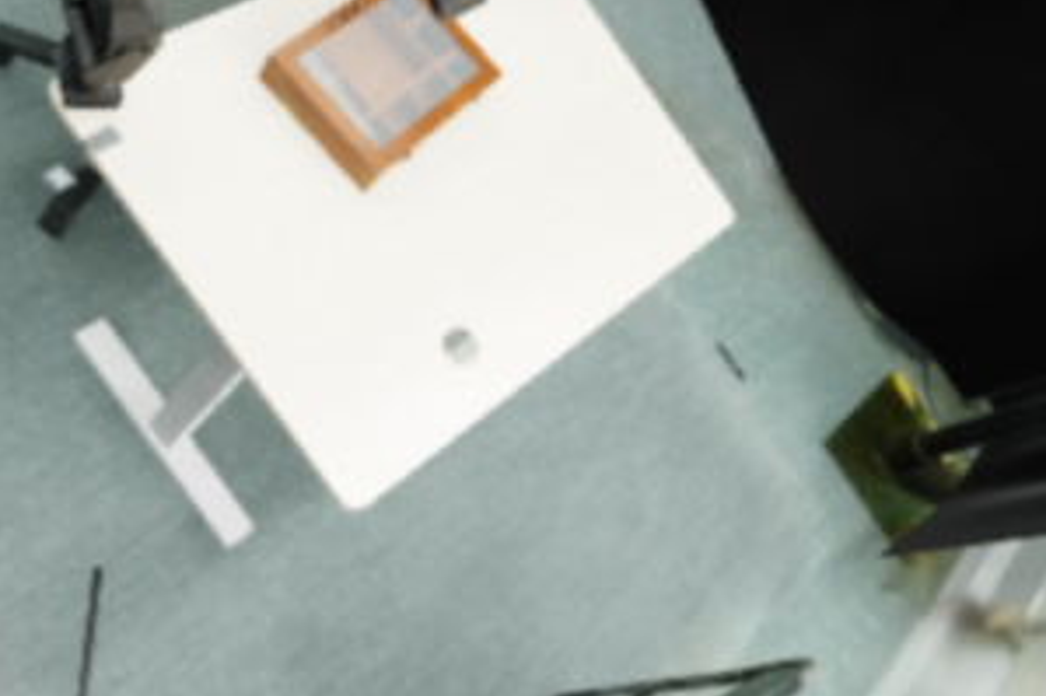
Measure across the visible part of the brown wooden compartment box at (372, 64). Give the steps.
Physical size ≈ 19.9 cm
Endpoints: (330, 14), (433, 138)
Size in the image = √((433 − 330)² + (138 − 14)²) = 161 px
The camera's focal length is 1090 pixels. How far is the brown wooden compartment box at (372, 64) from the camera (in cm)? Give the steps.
Distance from the camera = focal length × physical size / size in the image = 1090 × 19.9 / 161 = 134.7 cm
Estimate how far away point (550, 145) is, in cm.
154.4
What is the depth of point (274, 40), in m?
1.381
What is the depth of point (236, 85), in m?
1.336
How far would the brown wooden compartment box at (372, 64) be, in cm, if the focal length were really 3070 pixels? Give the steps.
Distance from the camera = focal length × physical size / size in the image = 3070 × 19.9 / 161 = 379.5 cm
